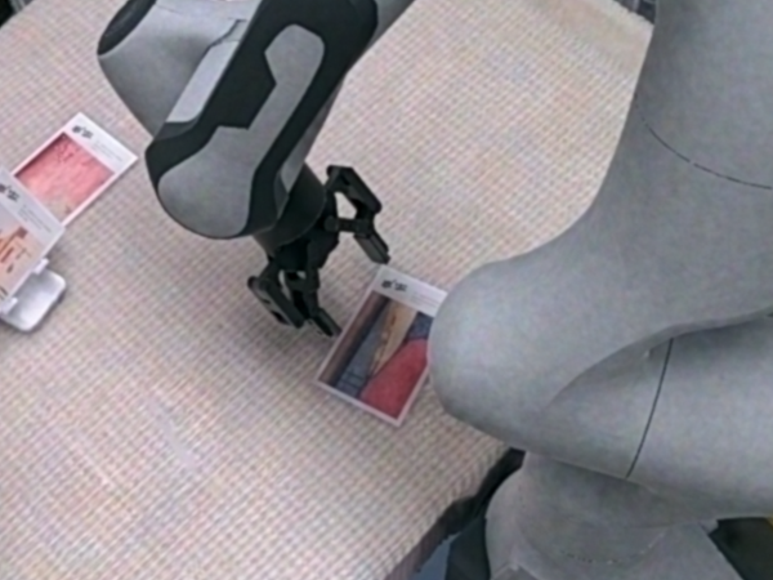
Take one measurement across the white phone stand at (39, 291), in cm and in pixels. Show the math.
True size ≈ 6.6 cm
Opposite edges: (12, 326), (54, 273)
Size in pixels = √((54 − 12)² + (326 − 273)²) = 68 px
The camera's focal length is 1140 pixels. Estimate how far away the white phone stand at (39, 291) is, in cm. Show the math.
Distance = focal length × true size ÷ size in pixels = 1140 × 6.6 ÷ 68 = 110.6 cm
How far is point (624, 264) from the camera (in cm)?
54.5
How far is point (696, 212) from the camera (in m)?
0.498
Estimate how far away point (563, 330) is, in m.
0.588
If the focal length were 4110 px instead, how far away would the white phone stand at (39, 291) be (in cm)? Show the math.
Distance = focal length × true size ÷ size in pixels = 4110 × 6.6 ÷ 68 = 398.9 cm
